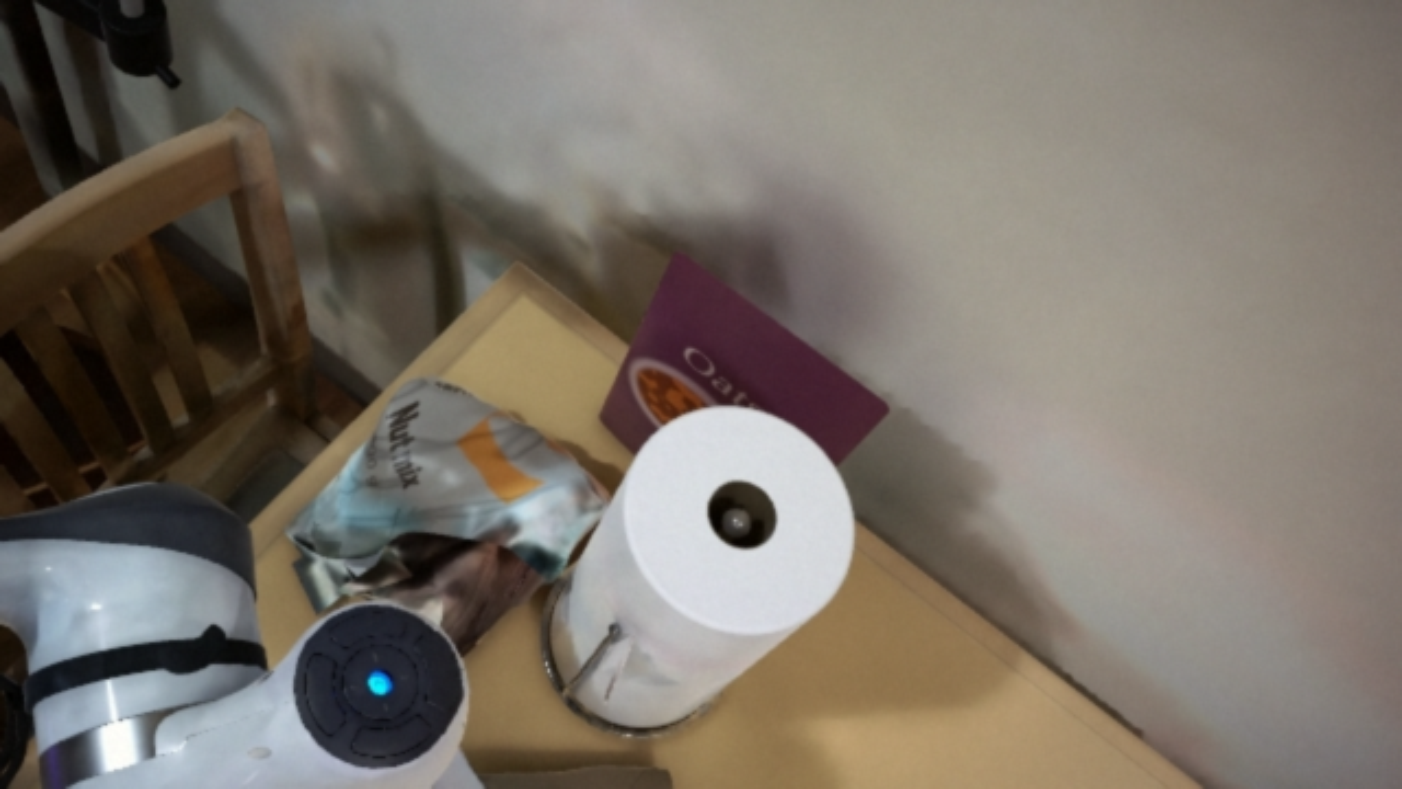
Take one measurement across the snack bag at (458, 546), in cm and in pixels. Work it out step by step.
Physical size: about 16.6 cm
Opposite edges: (350, 458), (526, 602)
Apparent size = sqrt((526 - 350)^2 + (602 - 458)^2) = 227 px
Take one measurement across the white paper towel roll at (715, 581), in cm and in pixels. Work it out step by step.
Physical size: about 13.7 cm
Opposite edges: (602, 519), (799, 627)
Apparent size = sqrt((799 - 602)^2 + (627 - 519)^2) = 225 px
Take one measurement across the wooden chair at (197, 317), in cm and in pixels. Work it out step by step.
Physical size: about 23.2 cm
Opposite edges: (48, 381), (299, 274)
Apparent size = sqrt((299 - 48)^2 + (381 - 274)^2) = 273 px
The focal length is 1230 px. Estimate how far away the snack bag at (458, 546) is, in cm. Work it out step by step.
Depth = focal length * physical size / apparent size = 1230 * 16.6 / 227 = 89.9 cm
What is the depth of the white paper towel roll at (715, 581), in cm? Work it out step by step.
Depth = focal length * physical size / apparent size = 1230 * 13.7 / 225 = 74.9 cm
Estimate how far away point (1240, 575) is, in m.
0.929
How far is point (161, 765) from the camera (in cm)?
50.0
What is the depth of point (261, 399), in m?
1.773
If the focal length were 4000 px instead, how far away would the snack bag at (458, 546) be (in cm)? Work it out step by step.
Depth = focal length * physical size / apparent size = 4000 * 16.6 / 227 = 292.5 cm
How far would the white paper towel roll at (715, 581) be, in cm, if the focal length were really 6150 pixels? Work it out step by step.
Depth = focal length * physical size / apparent size = 6150 * 13.7 / 225 = 374.5 cm
